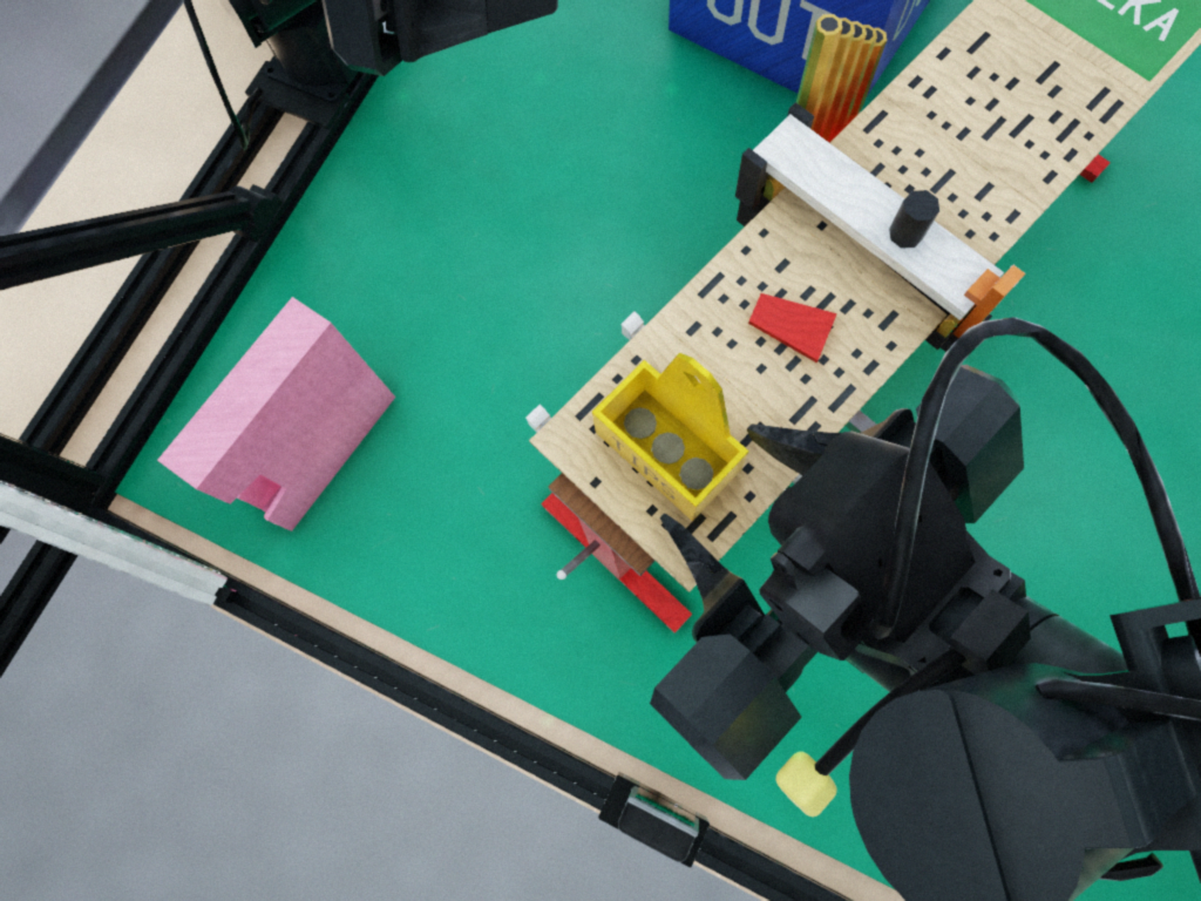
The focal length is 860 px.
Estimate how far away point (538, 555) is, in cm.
56.4
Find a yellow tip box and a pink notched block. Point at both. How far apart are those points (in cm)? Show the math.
Yellow tip box: pixel (677, 393), depth ≈ 39.7 cm
Pink notched block: pixel (287, 394), depth ≈ 48.1 cm
Difference across the image ≈ 21.1 cm
Depth difference = 48.1 - 39.7 = 8.4 cm
Distance = √(difference across the image² + depth difference²) = √(21.1² + 8.4²) = 22.7 cm
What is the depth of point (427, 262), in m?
0.627
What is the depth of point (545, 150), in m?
0.646
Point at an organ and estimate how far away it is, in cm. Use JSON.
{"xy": [863, 205], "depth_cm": 43.2}
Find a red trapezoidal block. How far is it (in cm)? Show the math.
Position in the image: (816, 327)
Opposite edges: (754, 308), (826, 338)
Size in pixels = √((826 - 754)² + (338 - 308)²) = 78 px
Real size ≈ 4.0 cm
Distance from the camera = focal length × real size / size in pixels = 860 × 4.0 / 78 = 44.1 cm
